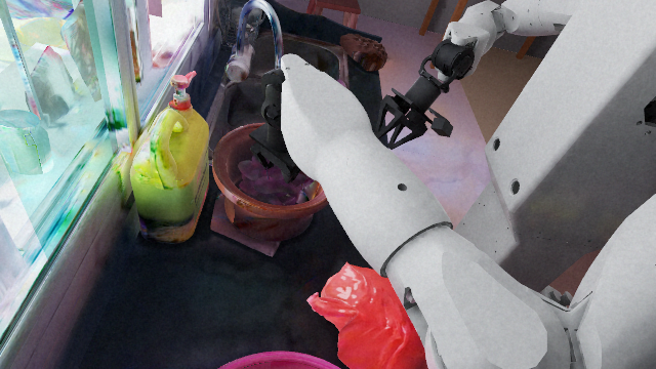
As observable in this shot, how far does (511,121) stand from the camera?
2.484ft

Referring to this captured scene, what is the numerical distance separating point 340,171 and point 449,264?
0.158 metres

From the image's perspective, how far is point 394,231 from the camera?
40.0 centimetres

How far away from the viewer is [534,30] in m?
0.929

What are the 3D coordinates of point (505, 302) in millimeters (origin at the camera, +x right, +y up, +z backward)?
(148, -99, -335)

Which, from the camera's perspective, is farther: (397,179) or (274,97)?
(274,97)

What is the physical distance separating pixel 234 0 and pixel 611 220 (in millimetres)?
1308

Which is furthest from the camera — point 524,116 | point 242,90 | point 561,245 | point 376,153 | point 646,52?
point 242,90

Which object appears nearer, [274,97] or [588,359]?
[588,359]

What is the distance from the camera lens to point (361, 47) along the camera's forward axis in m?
1.482

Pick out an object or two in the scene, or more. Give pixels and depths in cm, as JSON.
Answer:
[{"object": "flat purplish-brown square", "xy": [216, 223], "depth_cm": 85.6}, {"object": "yellow plastic jug", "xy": [162, 198], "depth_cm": 69.7}]

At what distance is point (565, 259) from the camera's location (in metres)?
0.811

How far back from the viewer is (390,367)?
0.655 metres

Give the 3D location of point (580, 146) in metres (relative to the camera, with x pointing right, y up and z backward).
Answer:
(0.381, 0.058, -0.605)

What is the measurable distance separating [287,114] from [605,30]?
466 mm

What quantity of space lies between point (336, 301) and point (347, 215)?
0.847 feet

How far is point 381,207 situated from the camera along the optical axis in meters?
0.411

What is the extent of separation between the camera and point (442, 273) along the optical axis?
1.166 ft
